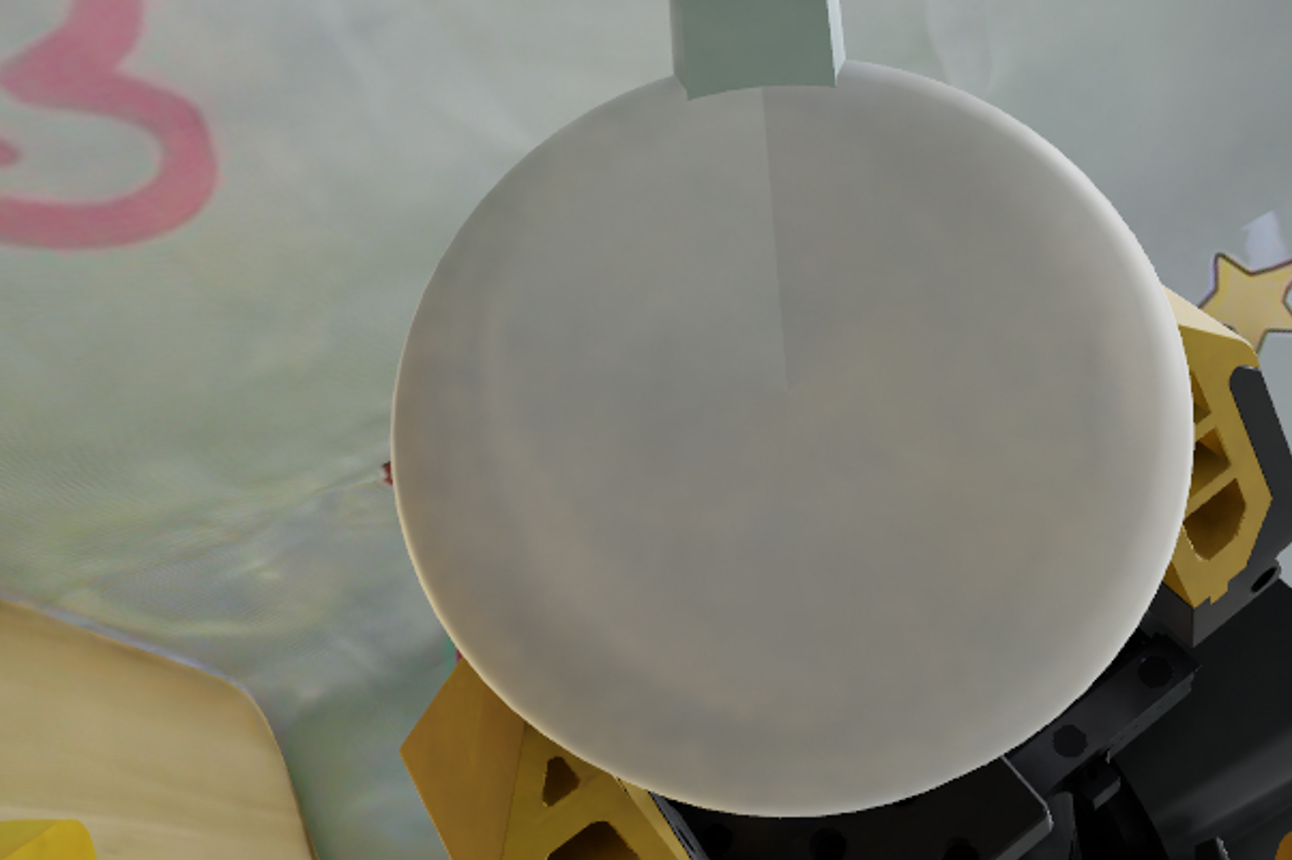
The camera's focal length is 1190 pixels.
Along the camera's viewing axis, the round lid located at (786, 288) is 0.128 metres out.
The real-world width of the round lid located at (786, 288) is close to 0.083 metres.
